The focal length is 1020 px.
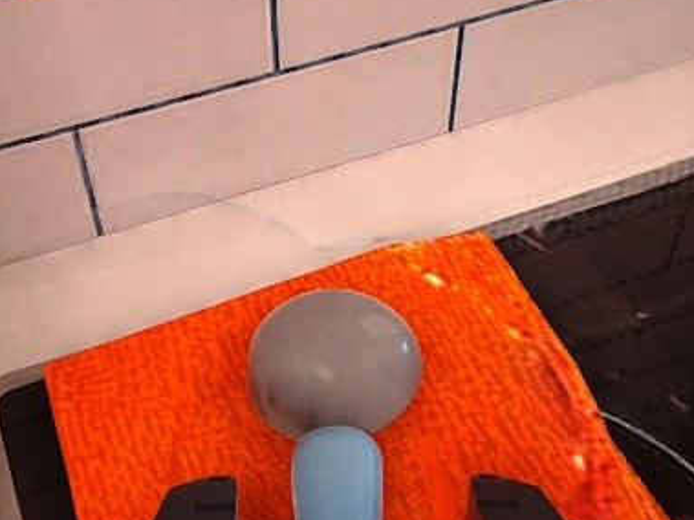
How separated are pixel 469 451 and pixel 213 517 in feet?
0.214

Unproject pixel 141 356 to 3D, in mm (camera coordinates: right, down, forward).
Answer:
(-44, 21, 215)

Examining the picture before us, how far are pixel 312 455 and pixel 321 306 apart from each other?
0.104 ft

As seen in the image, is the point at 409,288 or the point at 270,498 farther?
the point at 409,288

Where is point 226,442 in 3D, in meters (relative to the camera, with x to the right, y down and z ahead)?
(-0.024, 0.037, 0.204)

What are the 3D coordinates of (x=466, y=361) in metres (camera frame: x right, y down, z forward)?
(0.025, 0.021, 0.215)

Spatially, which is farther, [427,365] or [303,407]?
[427,365]

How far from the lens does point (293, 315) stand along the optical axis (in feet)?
0.662

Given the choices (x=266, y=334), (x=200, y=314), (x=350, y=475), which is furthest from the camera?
(x=200, y=314)

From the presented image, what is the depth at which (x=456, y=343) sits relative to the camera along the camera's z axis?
218mm

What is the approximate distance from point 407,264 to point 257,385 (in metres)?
0.050

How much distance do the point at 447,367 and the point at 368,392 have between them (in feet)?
0.087

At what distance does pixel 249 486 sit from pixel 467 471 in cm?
4.3

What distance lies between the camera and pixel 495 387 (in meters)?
0.211

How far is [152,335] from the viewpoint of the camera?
218mm

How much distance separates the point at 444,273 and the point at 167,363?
65 mm

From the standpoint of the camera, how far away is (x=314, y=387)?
193 mm

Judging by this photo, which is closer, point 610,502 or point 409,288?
point 610,502

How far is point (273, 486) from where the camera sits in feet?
0.649

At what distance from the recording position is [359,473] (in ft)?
0.596

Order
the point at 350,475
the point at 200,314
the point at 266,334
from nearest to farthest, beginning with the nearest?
the point at 350,475, the point at 266,334, the point at 200,314

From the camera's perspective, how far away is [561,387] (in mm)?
211

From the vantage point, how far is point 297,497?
0.182 meters
